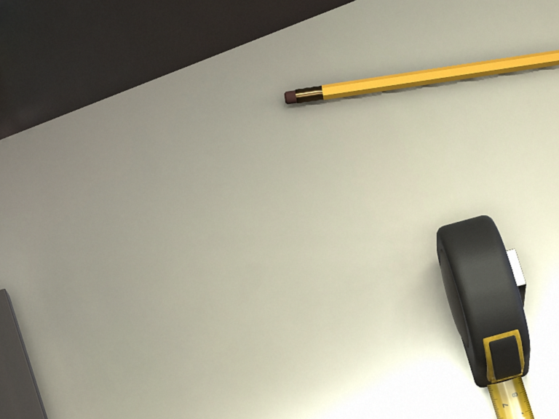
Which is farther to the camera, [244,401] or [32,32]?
[32,32]

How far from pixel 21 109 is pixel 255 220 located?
0.464 ft

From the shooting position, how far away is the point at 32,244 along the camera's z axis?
3.862 ft

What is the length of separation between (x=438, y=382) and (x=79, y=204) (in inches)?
8.22

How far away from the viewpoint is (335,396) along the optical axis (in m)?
1.140

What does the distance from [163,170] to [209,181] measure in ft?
0.083

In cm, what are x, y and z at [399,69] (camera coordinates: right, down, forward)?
(6.3, -7.4, 119.5)

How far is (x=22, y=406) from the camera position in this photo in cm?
113.4

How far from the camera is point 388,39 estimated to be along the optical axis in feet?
3.939

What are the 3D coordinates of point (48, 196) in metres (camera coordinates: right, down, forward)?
(-0.120, -0.007, 1.185)

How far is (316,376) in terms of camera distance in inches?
45.02

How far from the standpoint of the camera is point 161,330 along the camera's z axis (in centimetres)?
115.7

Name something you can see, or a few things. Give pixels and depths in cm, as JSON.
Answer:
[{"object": "yellow pencil", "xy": [464, 70], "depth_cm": 118.4}, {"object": "tape measure", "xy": [475, 288], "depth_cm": 108.4}]

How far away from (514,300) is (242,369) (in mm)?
151

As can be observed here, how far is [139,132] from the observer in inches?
46.98

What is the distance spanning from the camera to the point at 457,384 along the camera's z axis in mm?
1137
